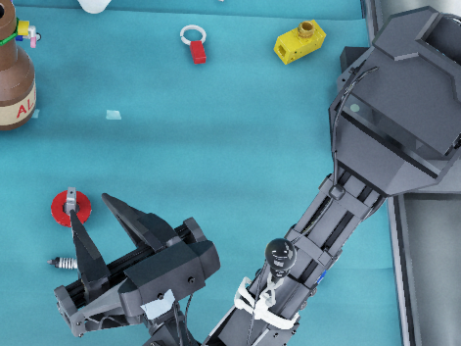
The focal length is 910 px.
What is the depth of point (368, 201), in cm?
71.5
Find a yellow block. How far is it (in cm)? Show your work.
Position in the image: (290, 45)
Endpoints: (278, 54), (321, 28)
Size in the image = √((321 − 278)² + (54 − 28)²) = 50 px
Physical size ≈ 6.1 cm
Distance = focal length × physical size ÷ size in the image = 910 × 6.1 ÷ 50 = 111.0 cm
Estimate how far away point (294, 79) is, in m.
1.109
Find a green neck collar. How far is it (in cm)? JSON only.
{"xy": [23, 29], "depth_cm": 92.2}
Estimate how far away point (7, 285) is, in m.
0.969
